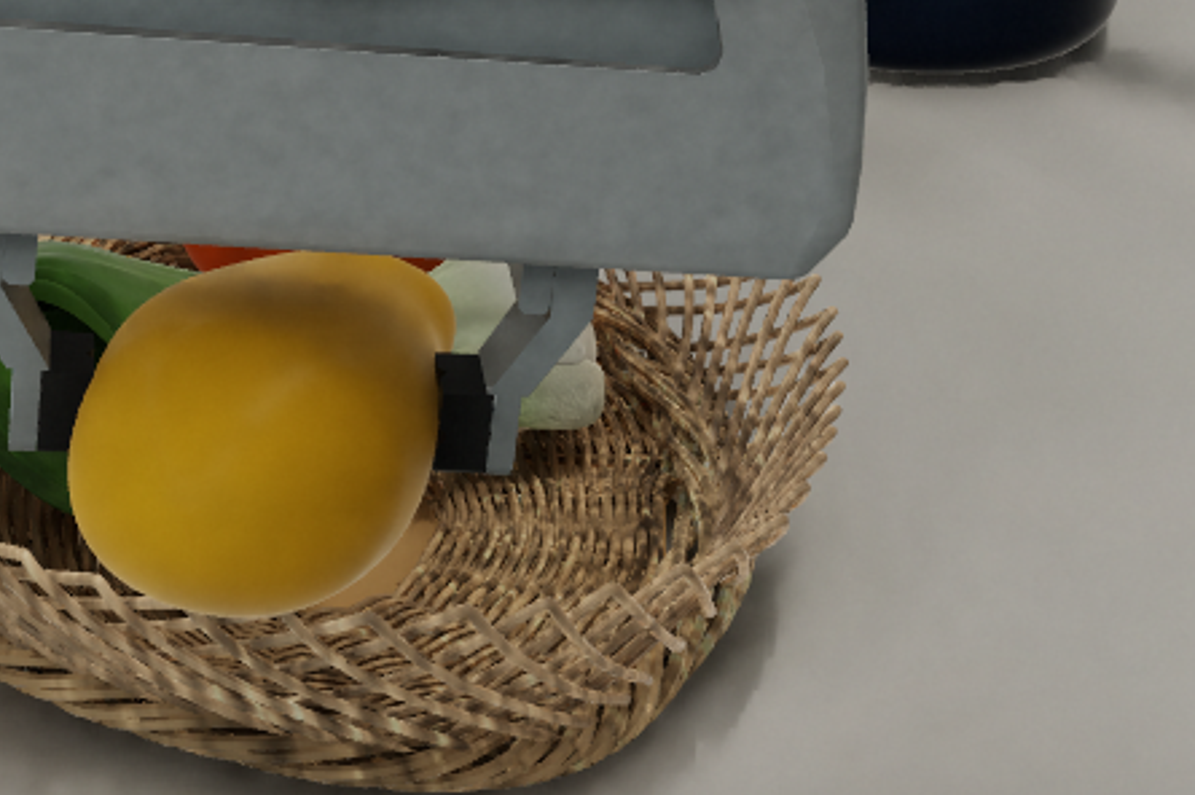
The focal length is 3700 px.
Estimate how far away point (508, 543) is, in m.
0.896
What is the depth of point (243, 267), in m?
0.692
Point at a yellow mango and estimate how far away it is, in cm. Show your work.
Location: (283, 390)
Edge pixels: (83, 397), (432, 459)
Span in pixels = √((432 − 83)² + (459 − 397)²) = 354 px
Actual span ≈ 6.2 cm
Depth = focal length × actual span / span in pixels = 3700 × 6.2 / 354 = 64.8 cm
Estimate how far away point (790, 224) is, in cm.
65.3
